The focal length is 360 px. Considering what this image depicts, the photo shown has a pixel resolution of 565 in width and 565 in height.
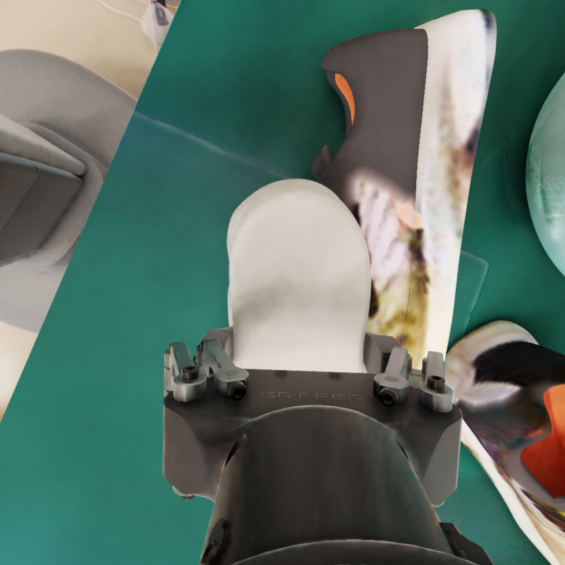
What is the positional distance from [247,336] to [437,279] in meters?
0.14

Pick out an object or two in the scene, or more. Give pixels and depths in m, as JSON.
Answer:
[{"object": "multicoloured trainer", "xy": [523, 439], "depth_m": 0.296}]

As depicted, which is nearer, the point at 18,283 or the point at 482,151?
the point at 482,151

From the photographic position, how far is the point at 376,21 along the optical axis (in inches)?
12.46

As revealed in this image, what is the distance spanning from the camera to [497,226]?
1.197 feet

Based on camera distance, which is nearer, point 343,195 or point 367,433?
point 367,433

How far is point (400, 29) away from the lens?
0.23 meters

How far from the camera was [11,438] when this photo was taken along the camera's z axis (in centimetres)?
31.3

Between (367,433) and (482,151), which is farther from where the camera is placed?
(482,151)

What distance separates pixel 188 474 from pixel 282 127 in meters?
0.28

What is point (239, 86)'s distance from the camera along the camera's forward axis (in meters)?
0.30

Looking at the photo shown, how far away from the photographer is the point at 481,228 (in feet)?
1.19

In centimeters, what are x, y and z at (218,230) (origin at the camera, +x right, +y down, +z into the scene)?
(-5.6, -4.7, 31.8)

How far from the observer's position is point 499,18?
0.34 meters

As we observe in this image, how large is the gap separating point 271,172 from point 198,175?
0.06 m

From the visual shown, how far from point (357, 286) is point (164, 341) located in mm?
208

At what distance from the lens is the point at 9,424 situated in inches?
12.24

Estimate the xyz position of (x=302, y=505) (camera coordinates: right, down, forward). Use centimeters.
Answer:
(0.3, 3.5, 6.0)
